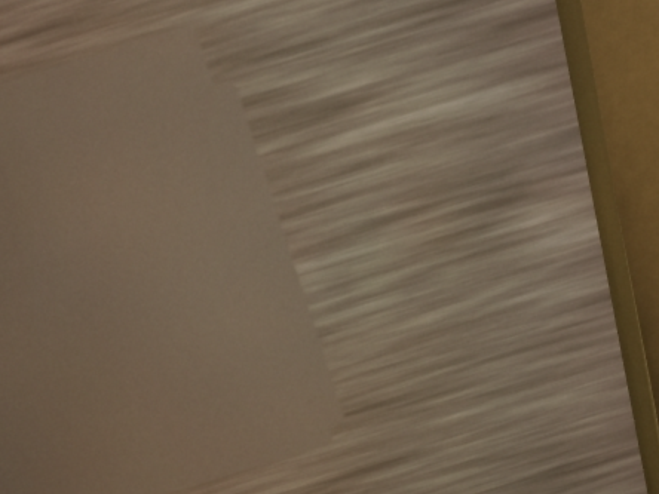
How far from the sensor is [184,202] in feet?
2.68

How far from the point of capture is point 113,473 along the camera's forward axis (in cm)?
90.9

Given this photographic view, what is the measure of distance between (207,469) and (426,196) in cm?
30.5

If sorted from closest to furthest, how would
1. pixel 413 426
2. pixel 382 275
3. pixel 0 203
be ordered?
1. pixel 0 203
2. pixel 382 275
3. pixel 413 426

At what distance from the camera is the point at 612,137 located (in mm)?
844

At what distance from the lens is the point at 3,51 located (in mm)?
756

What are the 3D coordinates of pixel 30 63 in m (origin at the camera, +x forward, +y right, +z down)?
(0.761, -0.214, -0.132)

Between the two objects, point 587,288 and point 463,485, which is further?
point 463,485

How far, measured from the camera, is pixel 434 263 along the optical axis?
33.98 inches

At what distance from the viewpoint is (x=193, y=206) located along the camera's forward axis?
82.0cm

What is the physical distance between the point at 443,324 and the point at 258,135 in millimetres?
226

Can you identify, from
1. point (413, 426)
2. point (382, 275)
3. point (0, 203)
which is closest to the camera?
point (0, 203)

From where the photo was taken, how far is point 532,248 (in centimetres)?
86.8

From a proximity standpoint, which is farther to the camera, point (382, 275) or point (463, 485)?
point (463, 485)

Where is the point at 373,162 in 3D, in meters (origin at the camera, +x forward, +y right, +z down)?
(0.822, 0.034, -0.065)

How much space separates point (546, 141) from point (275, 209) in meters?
0.22

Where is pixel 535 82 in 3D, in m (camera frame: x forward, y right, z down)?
(0.811, 0.157, -0.126)

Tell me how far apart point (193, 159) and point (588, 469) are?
46.0 cm

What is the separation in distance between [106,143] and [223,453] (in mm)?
292

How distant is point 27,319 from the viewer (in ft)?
2.76

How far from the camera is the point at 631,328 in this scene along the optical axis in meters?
0.91

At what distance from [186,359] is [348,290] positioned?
14.4 cm
